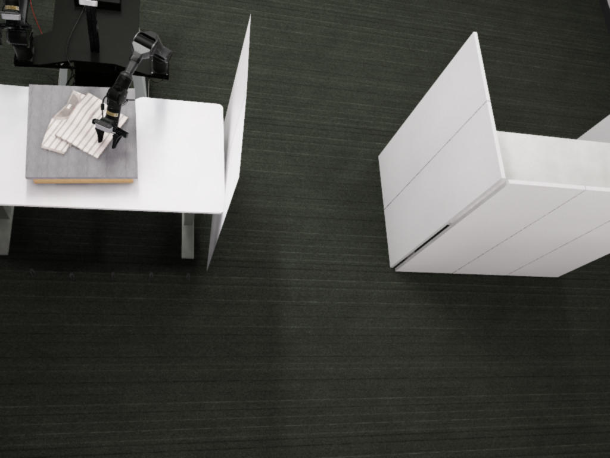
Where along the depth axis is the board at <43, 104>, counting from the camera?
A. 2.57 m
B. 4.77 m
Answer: A
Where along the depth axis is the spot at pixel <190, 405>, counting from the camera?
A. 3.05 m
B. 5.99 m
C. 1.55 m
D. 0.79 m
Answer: A
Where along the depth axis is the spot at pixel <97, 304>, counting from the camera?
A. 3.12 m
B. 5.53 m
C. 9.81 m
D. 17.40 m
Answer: A
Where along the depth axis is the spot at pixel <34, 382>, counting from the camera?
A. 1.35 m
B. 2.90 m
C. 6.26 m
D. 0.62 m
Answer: B
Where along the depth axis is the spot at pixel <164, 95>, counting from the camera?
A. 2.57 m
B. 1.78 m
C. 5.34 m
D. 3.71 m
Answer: D
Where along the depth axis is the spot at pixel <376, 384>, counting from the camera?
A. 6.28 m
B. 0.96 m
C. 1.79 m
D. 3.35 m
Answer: D
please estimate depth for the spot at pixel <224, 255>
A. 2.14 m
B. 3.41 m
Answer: B
